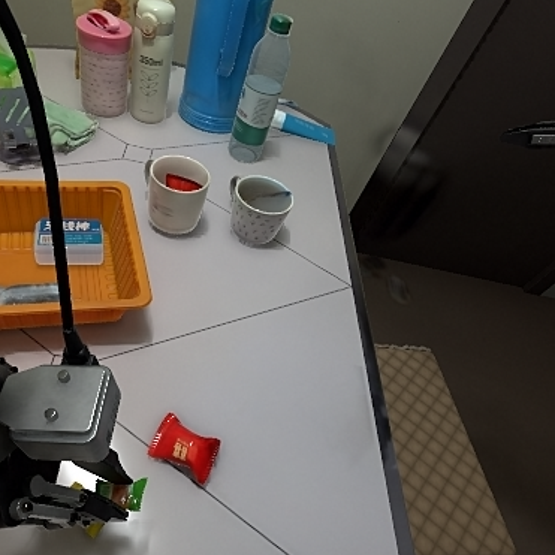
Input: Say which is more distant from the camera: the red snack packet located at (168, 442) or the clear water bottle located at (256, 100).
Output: the clear water bottle
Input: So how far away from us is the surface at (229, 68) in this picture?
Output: 27.9 inches
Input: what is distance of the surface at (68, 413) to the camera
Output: 6.9 inches
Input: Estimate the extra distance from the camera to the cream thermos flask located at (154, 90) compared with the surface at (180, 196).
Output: 7.2 inches
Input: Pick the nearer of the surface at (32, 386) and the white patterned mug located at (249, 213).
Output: the surface at (32, 386)
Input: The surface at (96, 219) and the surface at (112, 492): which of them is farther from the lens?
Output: the surface at (96, 219)
